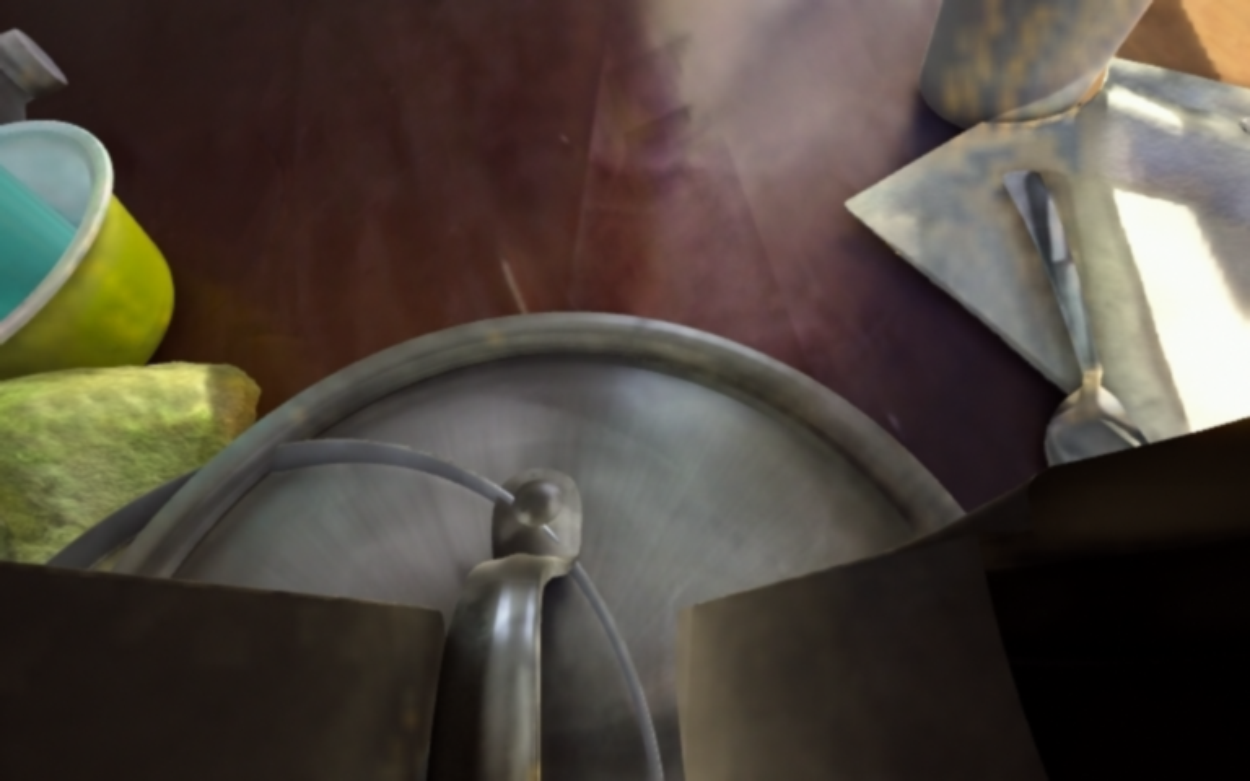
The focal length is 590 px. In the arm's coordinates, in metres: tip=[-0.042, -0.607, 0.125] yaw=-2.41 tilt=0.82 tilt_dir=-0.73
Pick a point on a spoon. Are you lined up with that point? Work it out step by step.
Spoon: pixel (1075, 414)
Where the gripper would land if it went straight down: (599, 654)
Offset right in the image ≈ 0.147 m
Offset up in the image ≈ 0.077 m
Image right, in the arm's axes = (cos(yaw), sin(yaw)) = (cos(-2.41), sin(-2.41)) = (-0.744, -0.668)
Image up, in the arm's axes = (-sin(yaw), cos(yaw)) = (0.668, -0.744)
Move = offset right × image right + offset up × image up = 0.147 × (-0.744, -0.668) + 0.077 × (0.668, -0.744) = (-0.058, -0.155) m
Goal = tip + move = (-0.042, -0.607) + (-0.058, -0.155) = (-0.100, -0.762) m
Length of the move = √((-0.058)² + (-0.155)²) = 0.165 m
Lined up (within 0.02 m)? 0.165 ≥ 0.02, so no
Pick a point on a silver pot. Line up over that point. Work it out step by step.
Silver pot: pixel (430, 464)
Where the gripper would land if it went straight down: (599, 654)
Offset right in the image ≈ -0.038 m
Offset up in the image ≈ 0.038 m
Image right, in the arm's axes = (cos(yaw), sin(yaw)) = (cos(-2.41), sin(-2.41)) = (-0.744, -0.668)
Image up, in the arm's axes = (-sin(yaw), cos(yaw)) = (0.668, -0.744)
Move = offset right × image right + offset up × image up = -0.038 × (-0.744, -0.668) + 0.038 × (0.668, -0.744) = (0.054, -0.003) m
Goal = tip + move = (-0.042, -0.607) + (0.054, -0.003) = (0.012, -0.610) m
Length of the move = √(0.054² + (-0.003)²) = 0.054 m
Already lined up (within 0.02 m)? 0.054 ≥ 0.02, so no
